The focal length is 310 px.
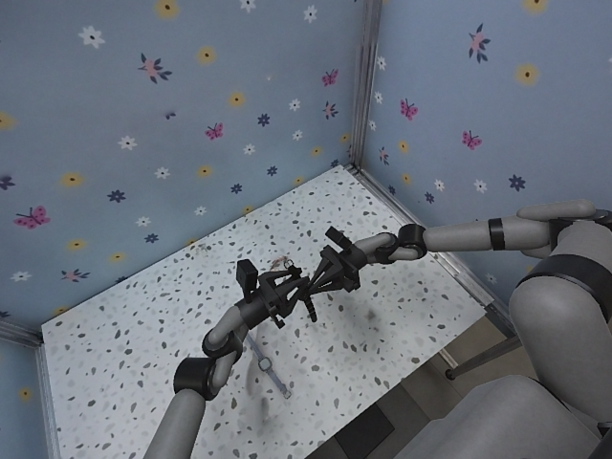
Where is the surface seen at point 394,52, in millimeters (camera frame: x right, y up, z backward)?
(231, 463, -818)

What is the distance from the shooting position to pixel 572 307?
1.056 feet

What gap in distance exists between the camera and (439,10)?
25.98 inches

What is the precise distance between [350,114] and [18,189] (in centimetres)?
89.1

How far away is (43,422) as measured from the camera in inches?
31.96

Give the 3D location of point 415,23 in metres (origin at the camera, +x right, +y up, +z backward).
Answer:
(0.253, 0.475, -0.723)

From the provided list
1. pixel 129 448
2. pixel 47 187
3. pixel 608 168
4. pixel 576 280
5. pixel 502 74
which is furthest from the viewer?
pixel 129 448

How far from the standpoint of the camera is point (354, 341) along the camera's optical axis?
0.833m

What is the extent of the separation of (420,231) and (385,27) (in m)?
0.539

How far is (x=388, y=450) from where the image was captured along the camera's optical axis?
114.2 centimetres

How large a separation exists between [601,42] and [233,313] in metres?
0.720

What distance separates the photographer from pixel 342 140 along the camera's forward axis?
1102 mm

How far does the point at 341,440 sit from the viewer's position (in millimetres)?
1161

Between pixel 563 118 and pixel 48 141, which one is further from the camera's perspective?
pixel 48 141

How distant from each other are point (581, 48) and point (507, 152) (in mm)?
226

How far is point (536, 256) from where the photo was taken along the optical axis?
1.908 feet

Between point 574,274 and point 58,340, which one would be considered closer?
point 574,274
